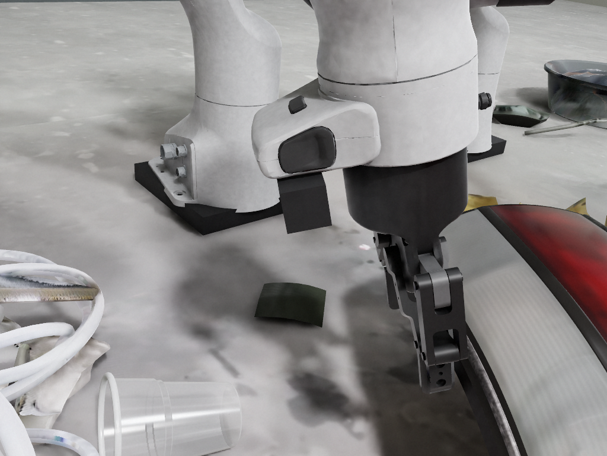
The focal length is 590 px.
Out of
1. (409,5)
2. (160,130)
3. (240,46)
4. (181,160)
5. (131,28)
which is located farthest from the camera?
(131,28)

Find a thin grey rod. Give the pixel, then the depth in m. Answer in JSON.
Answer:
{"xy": [530, 131], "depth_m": 1.276}

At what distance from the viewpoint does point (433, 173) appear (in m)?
0.328

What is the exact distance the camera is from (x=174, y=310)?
0.627m

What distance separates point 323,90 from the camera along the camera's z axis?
1.077 feet

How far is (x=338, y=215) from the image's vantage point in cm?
86.2

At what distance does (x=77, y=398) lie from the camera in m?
0.506

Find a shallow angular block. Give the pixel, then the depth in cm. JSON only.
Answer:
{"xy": [522, 113], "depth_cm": 131.9}

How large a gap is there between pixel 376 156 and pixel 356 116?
0.025 metres

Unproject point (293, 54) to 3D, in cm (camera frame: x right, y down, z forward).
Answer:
(-3.0, -52.8, 181.8)

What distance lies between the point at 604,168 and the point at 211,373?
92.3cm

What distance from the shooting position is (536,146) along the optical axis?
4.010 ft

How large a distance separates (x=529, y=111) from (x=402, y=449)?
1.037 m

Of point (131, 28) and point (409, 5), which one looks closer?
point (409, 5)

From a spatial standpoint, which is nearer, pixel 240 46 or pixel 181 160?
pixel 240 46

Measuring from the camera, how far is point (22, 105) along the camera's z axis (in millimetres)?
1173

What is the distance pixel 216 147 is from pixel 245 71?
104mm

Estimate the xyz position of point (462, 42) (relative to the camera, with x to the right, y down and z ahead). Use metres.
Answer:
(0.080, -0.093, 0.299)

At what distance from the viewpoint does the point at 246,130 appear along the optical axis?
75.6 cm
